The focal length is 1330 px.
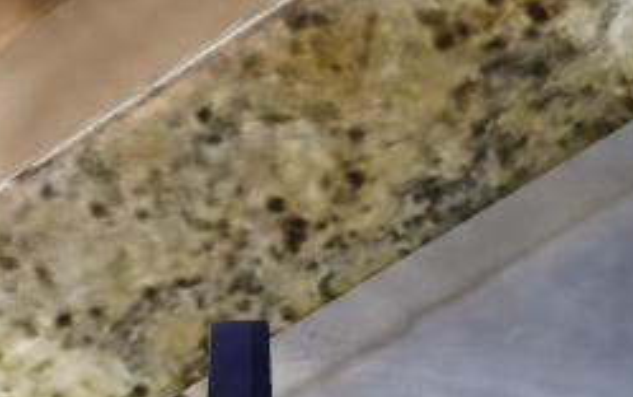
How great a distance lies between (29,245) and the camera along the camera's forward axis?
1.448 feet

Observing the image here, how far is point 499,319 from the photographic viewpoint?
0.624 m

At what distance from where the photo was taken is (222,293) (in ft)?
1.471

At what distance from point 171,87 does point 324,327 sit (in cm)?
22.3

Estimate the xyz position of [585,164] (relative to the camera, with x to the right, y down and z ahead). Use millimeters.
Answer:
(121, -15, 599)

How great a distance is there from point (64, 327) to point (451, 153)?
14.3 centimetres

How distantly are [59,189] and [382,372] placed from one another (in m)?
0.242

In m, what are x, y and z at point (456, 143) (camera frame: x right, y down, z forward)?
(0.045, -0.018, 0.433)

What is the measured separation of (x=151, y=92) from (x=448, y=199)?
103mm

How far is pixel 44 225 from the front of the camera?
43.9 cm

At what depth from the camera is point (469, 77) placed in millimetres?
425

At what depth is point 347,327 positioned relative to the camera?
2.037ft

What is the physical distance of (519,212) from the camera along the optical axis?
0.606m

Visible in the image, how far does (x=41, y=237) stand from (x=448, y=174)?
0.136 metres

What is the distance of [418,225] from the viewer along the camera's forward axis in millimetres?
442

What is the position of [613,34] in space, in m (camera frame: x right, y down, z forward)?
(0.094, -0.052, 0.422)

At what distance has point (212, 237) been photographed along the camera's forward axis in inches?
17.39

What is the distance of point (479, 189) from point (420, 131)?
0.028m
